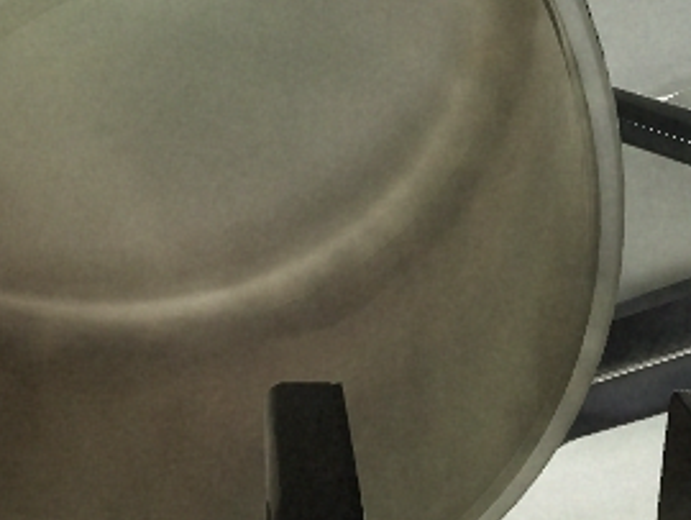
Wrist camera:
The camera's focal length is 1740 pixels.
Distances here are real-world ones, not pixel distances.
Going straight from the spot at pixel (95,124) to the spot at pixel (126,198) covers 14 mm.
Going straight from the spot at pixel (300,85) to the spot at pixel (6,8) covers 44 mm.
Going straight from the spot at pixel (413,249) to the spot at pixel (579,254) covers 71 mm.
